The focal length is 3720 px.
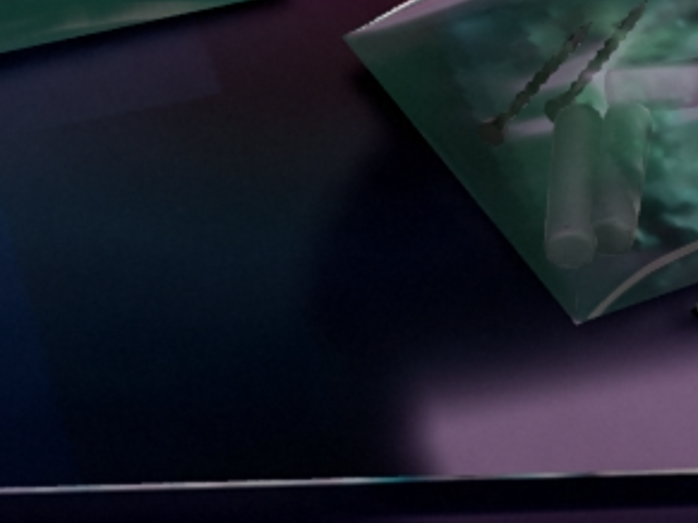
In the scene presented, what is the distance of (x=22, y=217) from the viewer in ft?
1.559

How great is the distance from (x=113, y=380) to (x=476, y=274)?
0.156 feet

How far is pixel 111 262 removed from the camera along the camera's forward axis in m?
0.468

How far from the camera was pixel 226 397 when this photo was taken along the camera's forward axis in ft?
1.477

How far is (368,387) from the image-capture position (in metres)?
0.451

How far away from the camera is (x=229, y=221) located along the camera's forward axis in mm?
473

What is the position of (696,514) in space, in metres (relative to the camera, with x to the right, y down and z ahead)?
(0.040, 0.029, 0.432)

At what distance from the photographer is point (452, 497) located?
43.6 centimetres

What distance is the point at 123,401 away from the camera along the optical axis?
45.0 centimetres

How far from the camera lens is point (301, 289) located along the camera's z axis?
0.464 meters

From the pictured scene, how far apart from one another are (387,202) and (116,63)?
4.6cm

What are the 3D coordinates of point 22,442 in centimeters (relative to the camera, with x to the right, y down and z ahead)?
(-3.9, 2.2, 44.6)

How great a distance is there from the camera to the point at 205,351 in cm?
45.6

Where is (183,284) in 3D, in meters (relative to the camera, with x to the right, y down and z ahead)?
(-0.021, 0.003, 0.465)
